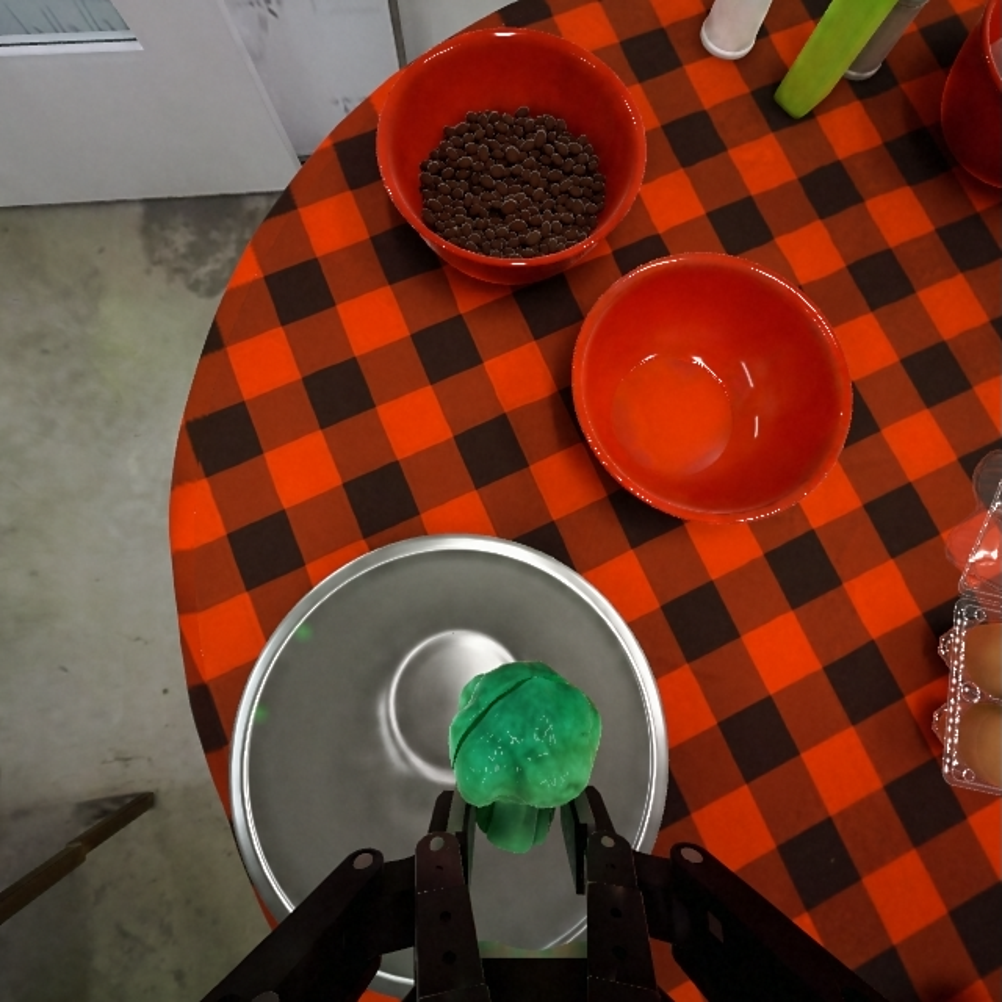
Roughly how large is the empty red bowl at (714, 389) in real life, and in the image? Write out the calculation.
True size ≈ 16.2 cm
Edge pixels: (571, 388), (851, 388)
Size in the image = 851 − 571 = 280 px
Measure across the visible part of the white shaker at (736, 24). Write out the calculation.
True size ≈ 4.0 cm
Edge pixels: (709, 13), (757, 34)
Size in the image = √((757 − 709)² + (34 − 13)²) = 52 px
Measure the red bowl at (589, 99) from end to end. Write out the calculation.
True size ≈ 16.3 cm
Edge pixels: (419, 57), (601, 239)
Size in the image = √((601 − 419)² + (239 − 57)²) = 257 px
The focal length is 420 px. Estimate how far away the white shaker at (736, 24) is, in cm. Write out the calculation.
Depth = focal length × true size ÷ size in the image = 420 × 4.0 ÷ 52 = 32.3 cm
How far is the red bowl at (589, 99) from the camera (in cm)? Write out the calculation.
Depth = focal length × true size ÷ size in the image = 420 × 16.3 ÷ 257 = 26.6 cm
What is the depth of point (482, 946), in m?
0.089
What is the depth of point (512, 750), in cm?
12.8
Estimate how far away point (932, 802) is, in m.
0.265
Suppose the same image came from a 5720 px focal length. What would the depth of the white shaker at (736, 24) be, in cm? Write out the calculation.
Depth = focal length × true size ÷ size in the image = 5720 × 4.0 ÷ 52 = 440.0 cm
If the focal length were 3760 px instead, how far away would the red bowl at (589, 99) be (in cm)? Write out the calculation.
Depth = focal length × true size ÷ size in the image = 3760 × 16.3 ÷ 257 = 238.5 cm
